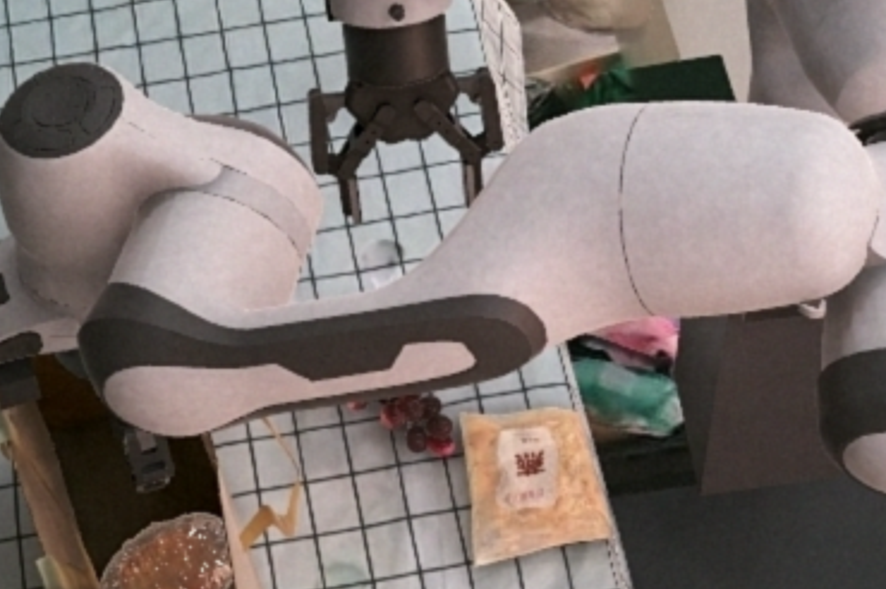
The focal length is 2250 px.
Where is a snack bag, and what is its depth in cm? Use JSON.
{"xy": [525, 494], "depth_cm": 179.5}
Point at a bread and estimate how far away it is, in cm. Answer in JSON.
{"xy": [154, 578], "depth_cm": 166.0}
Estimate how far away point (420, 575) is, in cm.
178.8
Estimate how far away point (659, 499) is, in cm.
244.4
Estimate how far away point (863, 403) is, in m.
1.09
